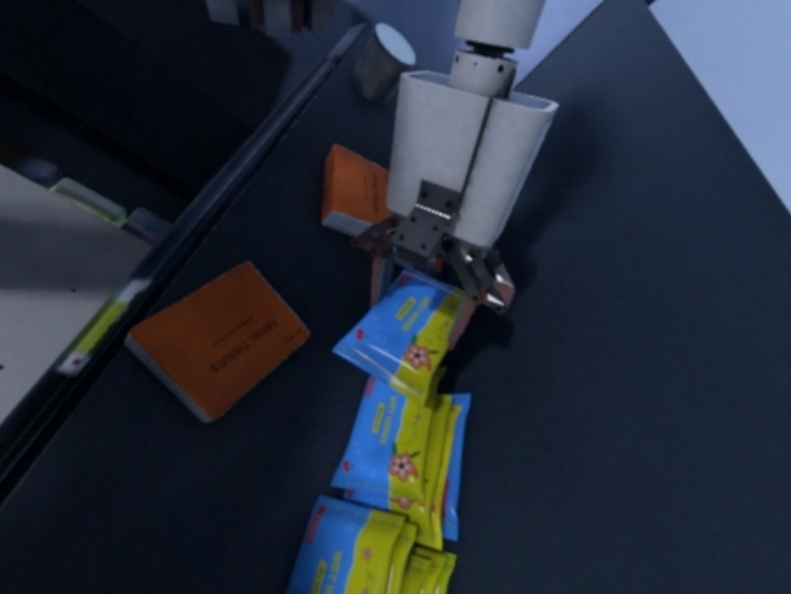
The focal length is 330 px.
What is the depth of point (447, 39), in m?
0.681
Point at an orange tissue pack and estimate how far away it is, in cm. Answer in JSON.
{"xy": [237, 336], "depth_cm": 26.9}
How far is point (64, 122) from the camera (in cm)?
103.8
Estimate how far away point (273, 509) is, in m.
0.274
